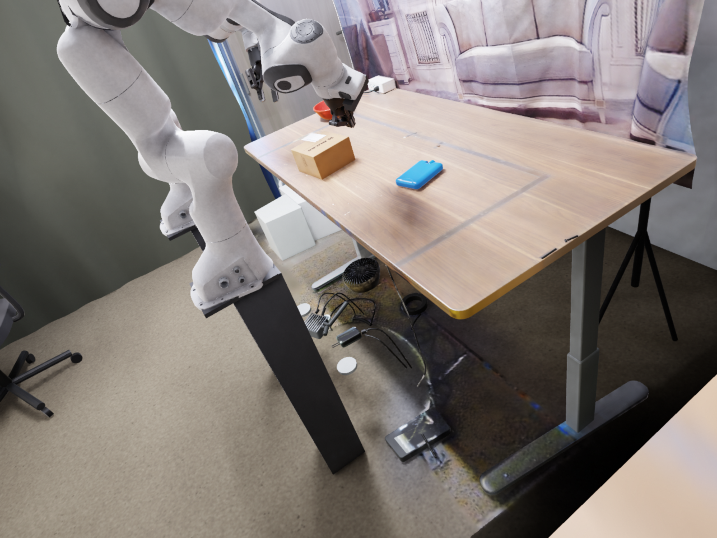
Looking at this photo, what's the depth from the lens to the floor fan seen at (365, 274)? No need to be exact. About 8 feet.
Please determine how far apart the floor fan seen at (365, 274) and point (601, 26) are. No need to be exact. About 5 feet.
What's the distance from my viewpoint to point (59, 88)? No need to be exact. About 8 feet.
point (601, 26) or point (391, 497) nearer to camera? Point (601, 26).
